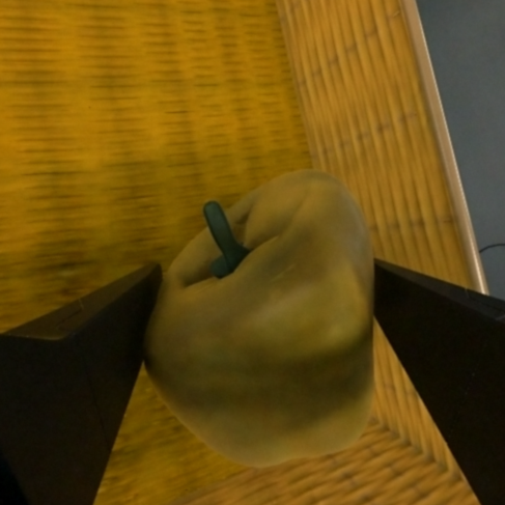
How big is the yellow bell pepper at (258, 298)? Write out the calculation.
Physical size ≈ 9.2 cm
Endpoints: (258, 186), (258, 467)
Size in pixels = 467 − 186 = 281 px
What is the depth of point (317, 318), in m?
0.071
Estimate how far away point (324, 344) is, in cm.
7.3
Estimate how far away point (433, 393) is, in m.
0.078
